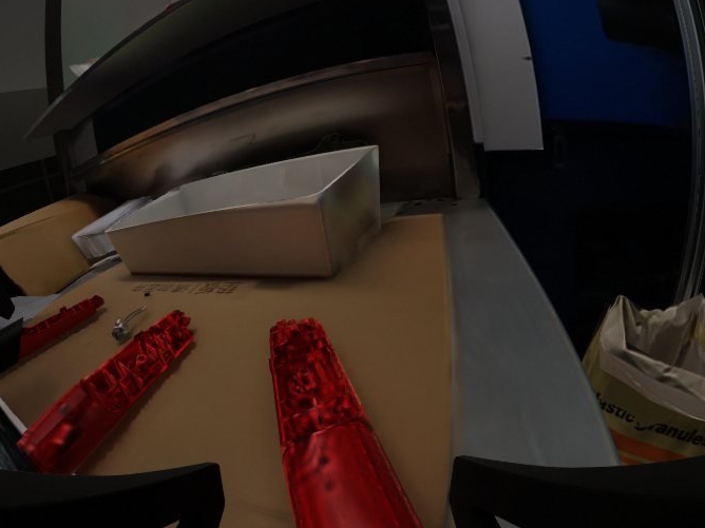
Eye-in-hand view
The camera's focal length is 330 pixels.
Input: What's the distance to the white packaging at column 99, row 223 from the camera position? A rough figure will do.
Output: approx. 53 cm
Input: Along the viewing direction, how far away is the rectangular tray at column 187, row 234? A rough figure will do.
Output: approx. 32 cm
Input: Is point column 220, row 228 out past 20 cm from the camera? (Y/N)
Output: Y
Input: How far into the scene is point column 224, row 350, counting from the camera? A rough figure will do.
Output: approx. 21 cm
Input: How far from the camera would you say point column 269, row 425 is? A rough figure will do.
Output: approx. 14 cm
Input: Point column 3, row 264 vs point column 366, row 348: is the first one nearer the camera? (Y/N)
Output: N
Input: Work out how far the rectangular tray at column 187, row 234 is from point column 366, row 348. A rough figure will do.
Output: approx. 24 cm
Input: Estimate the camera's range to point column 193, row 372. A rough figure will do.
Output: approx. 19 cm
